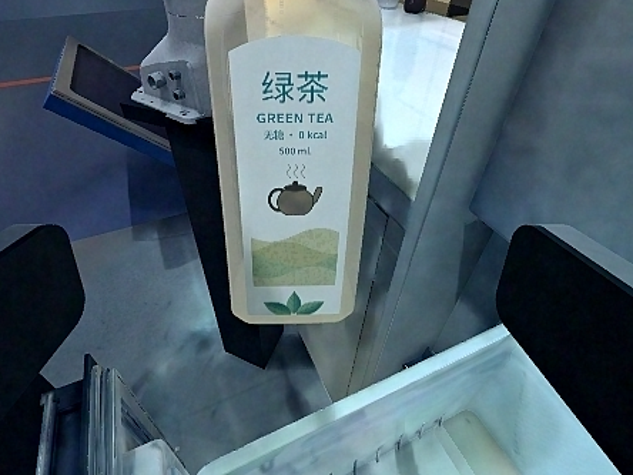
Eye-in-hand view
[request] How far is the fingertip position from the drink bottle at pixel (274, 104) (cm)?
[reply] 5.6
[request] How far forward is the point at (454, 70), measured from the fingertips along where the gripper points (cm)?
[reply] 20.1
[request] Give the along-axis distance from the fingertip plane to the point at (156, 431). Give it in cm.
[reply] 14.2
[request] What lateral correction lines the TCP up with the point at (454, 70) (cm)?
[reply] right 11.8
[request] In the wrist camera image, does the gripper need to move up or down to point straight at the point at (454, 70)?
[reply] up
[request] The point at (156, 431) on the left side of the tool? (Y/N)
[reply] Y
[request] Based on the wrist camera, what up or down move of the end effector aligns it with the point at (156, 431) (cm)?
[reply] down 27.8
